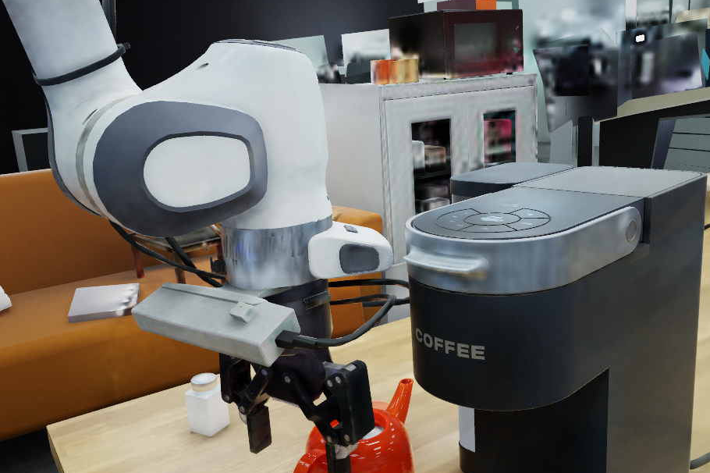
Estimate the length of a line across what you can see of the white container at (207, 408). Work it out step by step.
Real span ≈ 7.4 cm
Opposite edges: (202, 373), (211, 436)
Span in the image = √((211 - 202)² + (436 - 373)²) = 64 px
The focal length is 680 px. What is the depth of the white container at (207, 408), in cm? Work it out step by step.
Depth = focal length · real span / span in the image = 680 · 7.4 / 64 = 78.6 cm
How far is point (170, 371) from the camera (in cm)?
218.9
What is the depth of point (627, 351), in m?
0.498
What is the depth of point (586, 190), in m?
0.532
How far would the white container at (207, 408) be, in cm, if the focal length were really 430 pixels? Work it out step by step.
Depth = focal length · real span / span in the image = 430 · 7.4 / 64 = 49.7 cm
